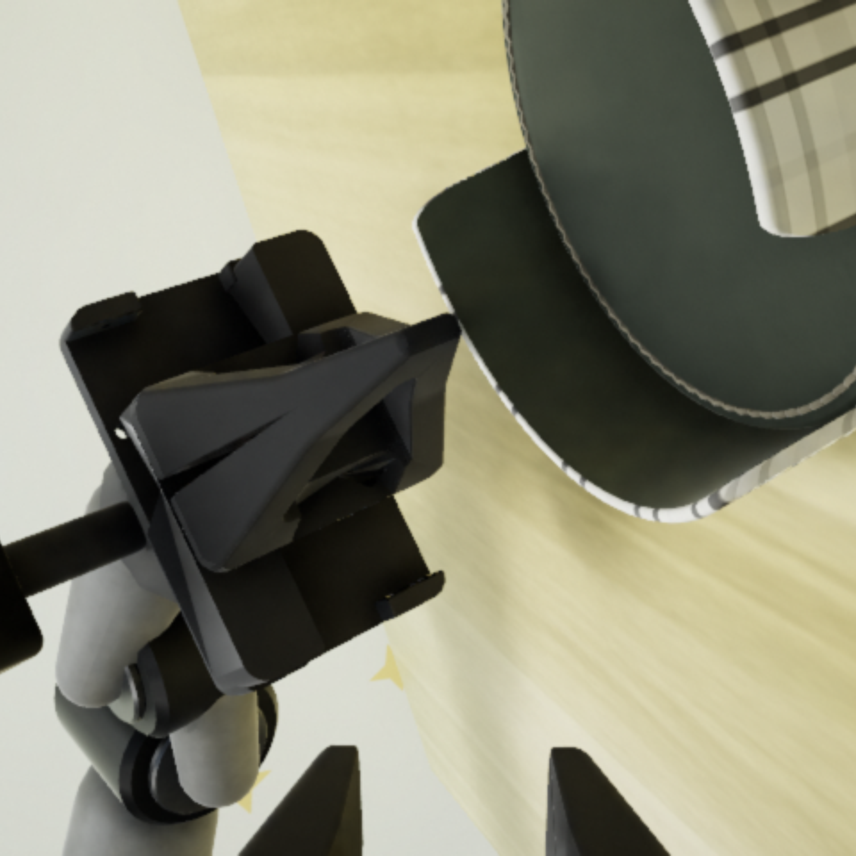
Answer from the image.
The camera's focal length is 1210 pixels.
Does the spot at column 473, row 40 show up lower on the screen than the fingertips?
no
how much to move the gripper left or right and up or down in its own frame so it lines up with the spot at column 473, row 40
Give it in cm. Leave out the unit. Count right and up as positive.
(0.4, 4.2)
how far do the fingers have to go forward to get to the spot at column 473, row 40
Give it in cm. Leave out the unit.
19.2
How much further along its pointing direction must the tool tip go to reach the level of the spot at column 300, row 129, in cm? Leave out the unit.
32.6
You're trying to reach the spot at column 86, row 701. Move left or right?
left
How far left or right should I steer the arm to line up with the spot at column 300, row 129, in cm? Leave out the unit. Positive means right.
-5.1
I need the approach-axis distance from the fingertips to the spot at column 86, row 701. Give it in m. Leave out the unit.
0.208
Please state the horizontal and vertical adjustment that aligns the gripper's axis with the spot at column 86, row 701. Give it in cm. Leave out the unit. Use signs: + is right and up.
(-10.9, -15.5)
